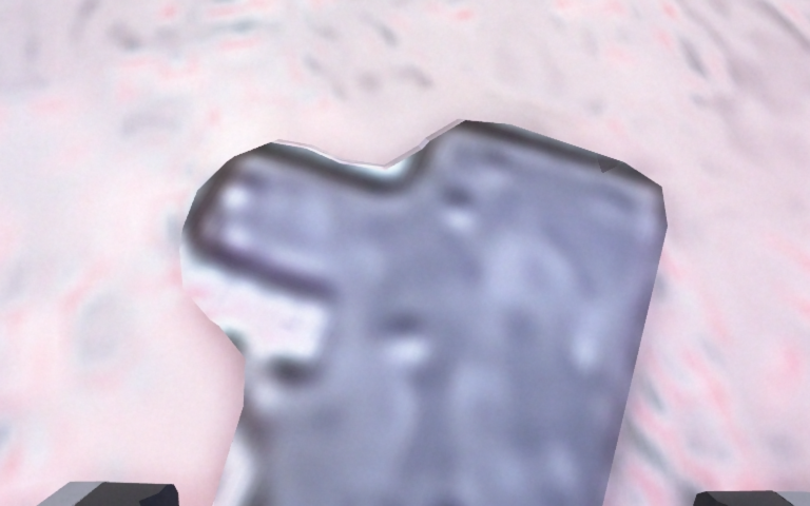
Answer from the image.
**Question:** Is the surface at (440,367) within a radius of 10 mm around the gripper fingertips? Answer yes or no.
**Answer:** no

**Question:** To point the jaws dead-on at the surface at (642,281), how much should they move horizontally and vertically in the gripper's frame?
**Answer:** 37 mm right; 36 mm up

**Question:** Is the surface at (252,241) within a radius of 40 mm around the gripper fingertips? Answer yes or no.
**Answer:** no

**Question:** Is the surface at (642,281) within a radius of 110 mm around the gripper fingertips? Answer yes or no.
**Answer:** yes

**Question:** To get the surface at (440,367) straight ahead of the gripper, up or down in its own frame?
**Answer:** up

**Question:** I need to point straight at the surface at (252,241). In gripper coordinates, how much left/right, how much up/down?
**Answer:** 32 mm left; 43 mm up

